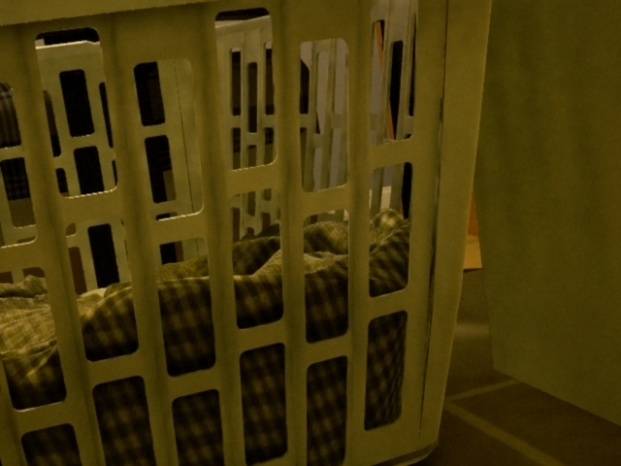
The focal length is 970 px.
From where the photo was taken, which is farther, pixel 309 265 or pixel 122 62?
pixel 309 265

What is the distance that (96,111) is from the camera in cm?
87.2

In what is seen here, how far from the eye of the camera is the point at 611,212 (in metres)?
0.47

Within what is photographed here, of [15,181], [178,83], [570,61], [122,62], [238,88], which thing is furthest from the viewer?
[238,88]

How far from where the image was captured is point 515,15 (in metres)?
0.52

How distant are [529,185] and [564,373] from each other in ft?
0.35

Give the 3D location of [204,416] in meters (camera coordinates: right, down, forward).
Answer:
(-0.047, 0.082, 0.429)

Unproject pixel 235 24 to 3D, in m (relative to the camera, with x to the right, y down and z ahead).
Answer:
(-0.067, -0.184, 0.855)

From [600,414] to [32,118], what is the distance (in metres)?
0.33

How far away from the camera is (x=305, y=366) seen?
1.402 ft

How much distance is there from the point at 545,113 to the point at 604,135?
50 mm

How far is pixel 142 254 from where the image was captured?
382mm

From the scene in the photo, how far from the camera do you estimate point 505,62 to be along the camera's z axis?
1.766 feet

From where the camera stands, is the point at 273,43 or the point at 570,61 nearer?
the point at 273,43

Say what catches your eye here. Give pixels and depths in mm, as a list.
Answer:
- white laundry basket [154,32]: 353 mm

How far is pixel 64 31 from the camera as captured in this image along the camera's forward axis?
3.509 feet

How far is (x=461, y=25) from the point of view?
412 mm

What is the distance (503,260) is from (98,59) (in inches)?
18.19
